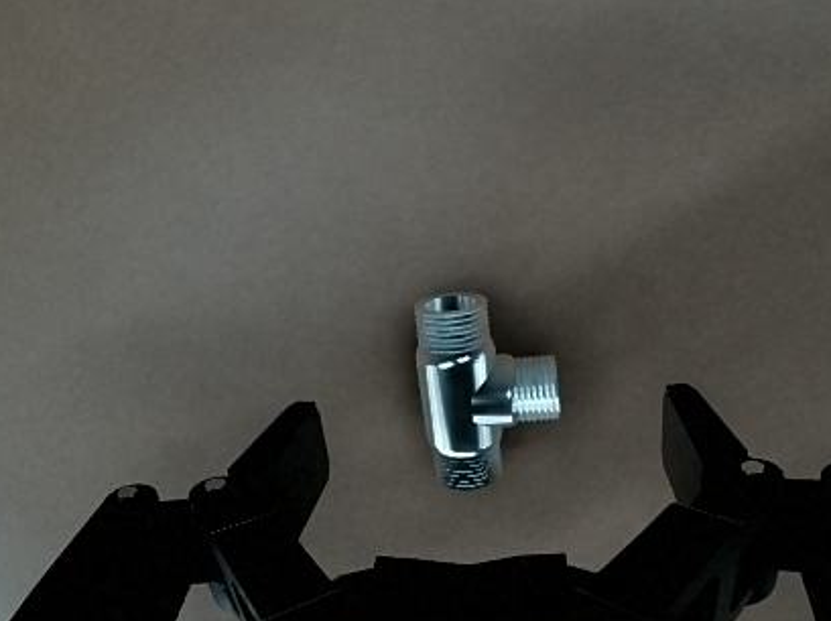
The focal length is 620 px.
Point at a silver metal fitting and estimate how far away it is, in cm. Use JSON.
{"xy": [470, 386], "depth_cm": 16.4}
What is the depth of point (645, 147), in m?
0.173
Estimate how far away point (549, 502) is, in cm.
19.6
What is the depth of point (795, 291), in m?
0.179
